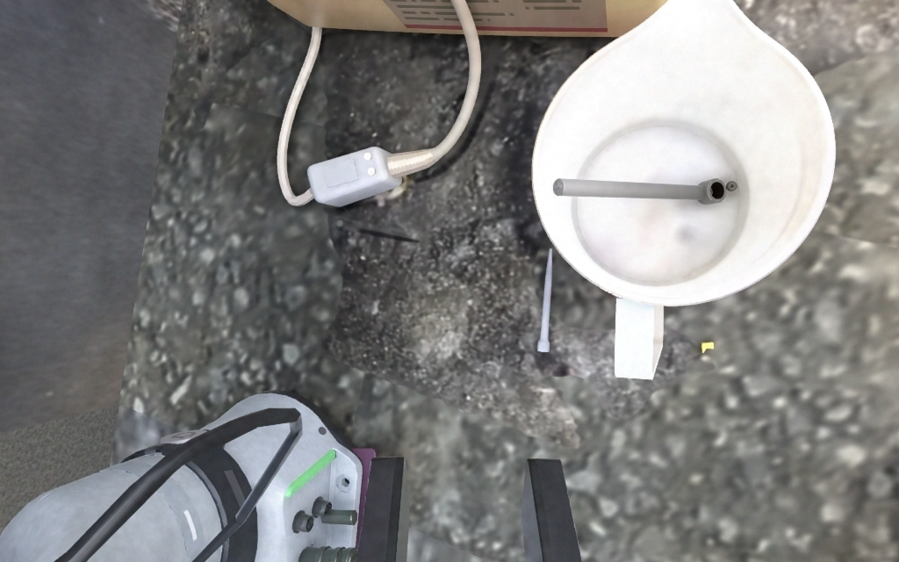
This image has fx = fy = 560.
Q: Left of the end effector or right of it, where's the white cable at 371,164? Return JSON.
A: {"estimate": "left"}
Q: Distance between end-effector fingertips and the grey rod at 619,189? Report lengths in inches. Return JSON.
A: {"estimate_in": 10.3}
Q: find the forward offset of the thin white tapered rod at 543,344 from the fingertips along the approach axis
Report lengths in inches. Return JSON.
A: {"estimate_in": 11.5}
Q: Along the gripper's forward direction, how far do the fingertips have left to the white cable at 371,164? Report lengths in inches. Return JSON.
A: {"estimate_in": 15.1}
